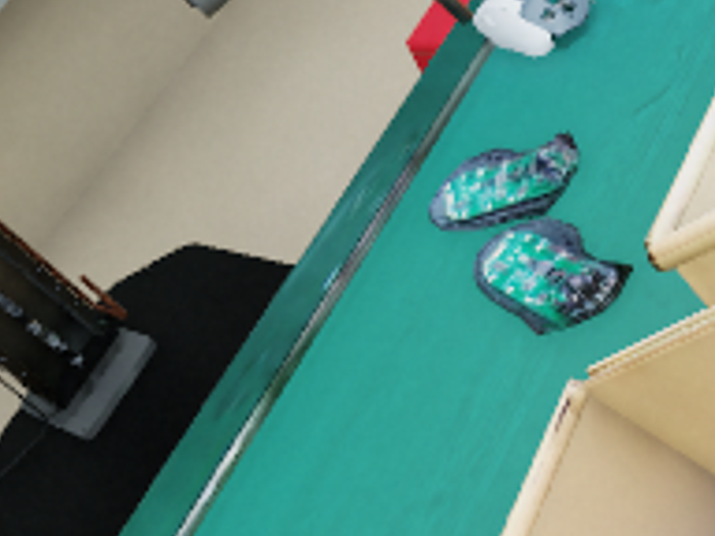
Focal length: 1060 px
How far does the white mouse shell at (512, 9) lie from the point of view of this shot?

0.82 m.

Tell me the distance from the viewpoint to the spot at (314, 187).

2.16 m.

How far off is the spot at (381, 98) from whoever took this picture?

2.23 m.

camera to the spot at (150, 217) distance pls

2.41 m.

